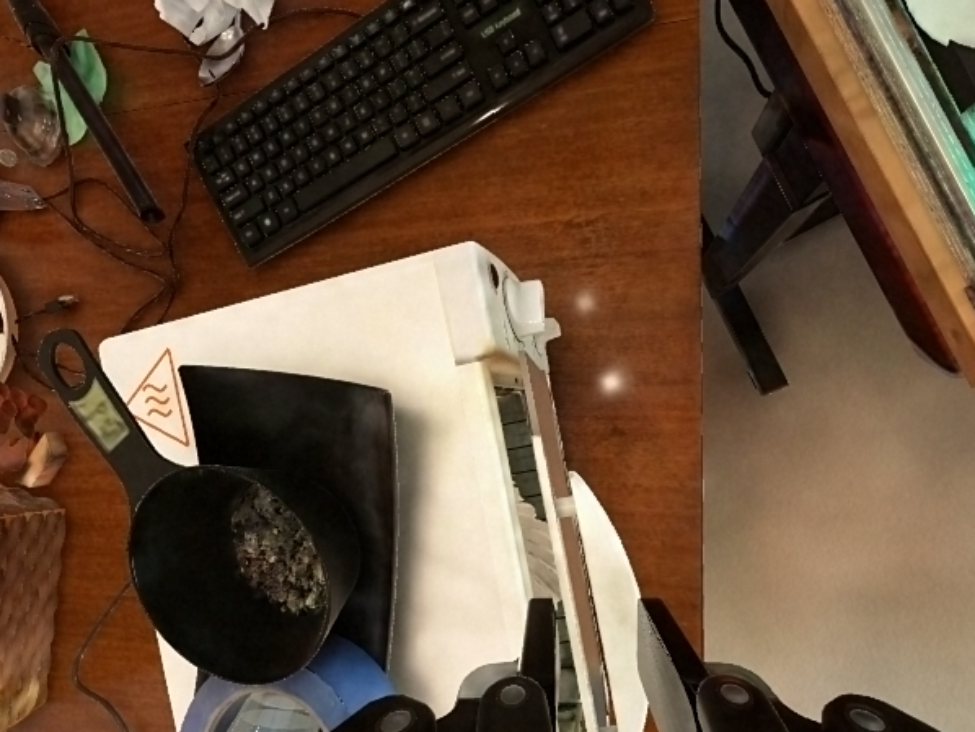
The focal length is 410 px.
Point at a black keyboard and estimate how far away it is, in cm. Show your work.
Position in the image: (331, 149)
Opposite edges: (380, 5), (466, 138)
Size in the image = sqrt((466 - 380)^2 + (138 - 5)^2) = 158 px
Physical size ≈ 14.1 cm
Distance from the camera = focal length * physical size / size in the image = 410 * 14.1 / 158 = 36.6 cm
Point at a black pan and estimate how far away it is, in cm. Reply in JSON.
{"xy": [202, 615], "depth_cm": 17.7}
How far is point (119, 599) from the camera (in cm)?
48.1
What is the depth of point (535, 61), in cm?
36.3
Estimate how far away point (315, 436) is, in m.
0.191
